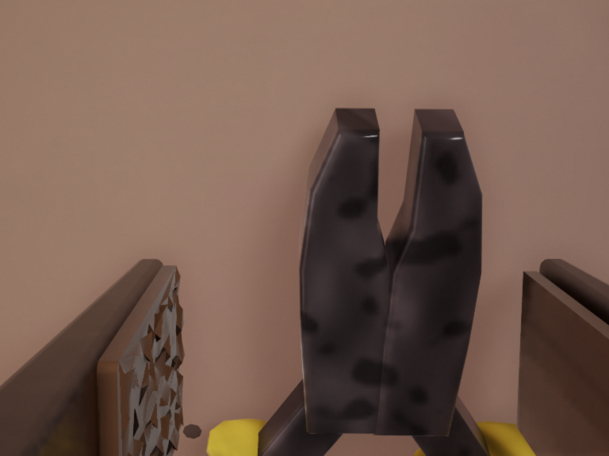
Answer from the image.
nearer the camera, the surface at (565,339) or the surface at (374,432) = The surface at (565,339).
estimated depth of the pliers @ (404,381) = 134 mm.
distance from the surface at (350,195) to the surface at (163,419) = 38 mm.
